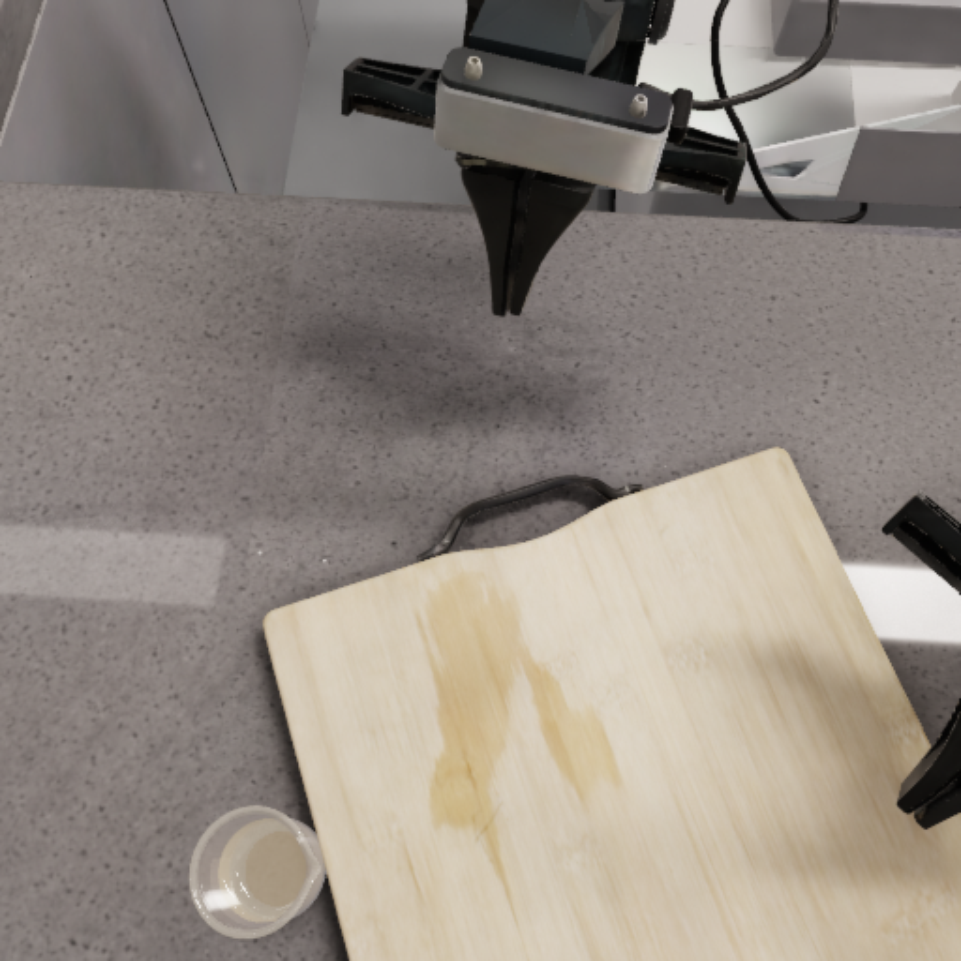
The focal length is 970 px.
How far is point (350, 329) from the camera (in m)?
0.540
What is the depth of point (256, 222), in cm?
56.5
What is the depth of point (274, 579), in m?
0.489
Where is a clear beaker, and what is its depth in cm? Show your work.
Position in the image: (233, 862)
Endpoints: (204, 921), (302, 824)
Size in the image = √((302 - 204)² + (921 - 824)²) = 138 px
Real size ≈ 5.4 cm
Depth = focal length · real size / size in the image = 970 · 5.4 / 138 = 38.0 cm
